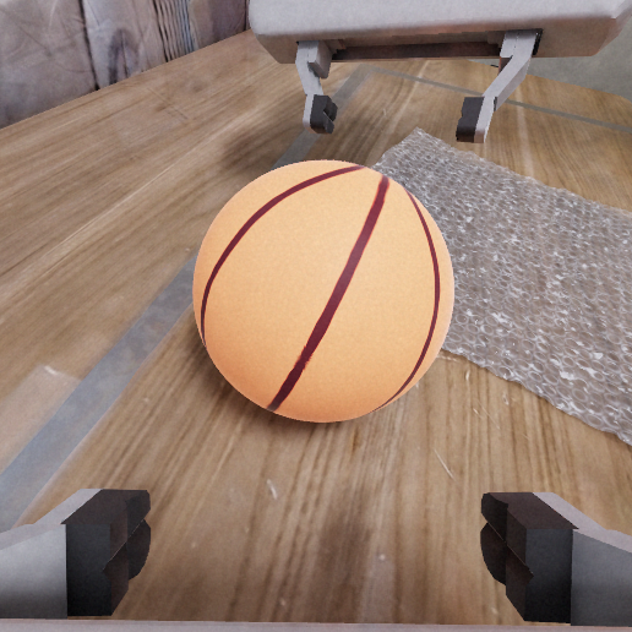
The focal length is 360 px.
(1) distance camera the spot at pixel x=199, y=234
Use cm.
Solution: Looking through the camera, the spot at pixel x=199, y=234 is about 28.3 centimetres away.
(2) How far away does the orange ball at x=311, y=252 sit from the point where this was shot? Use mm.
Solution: The range from the camera to the orange ball at x=311, y=252 is 117 millimetres.
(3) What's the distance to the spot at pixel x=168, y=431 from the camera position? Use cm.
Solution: From where the picture was taken, the spot at pixel x=168, y=431 is about 17.6 centimetres away.
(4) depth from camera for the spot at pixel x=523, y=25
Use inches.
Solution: The estimated depth of the spot at pixel x=523, y=25 from the camera is 7.2 inches.
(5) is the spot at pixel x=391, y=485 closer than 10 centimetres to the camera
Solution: No.
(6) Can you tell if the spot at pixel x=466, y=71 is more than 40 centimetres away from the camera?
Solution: Yes.
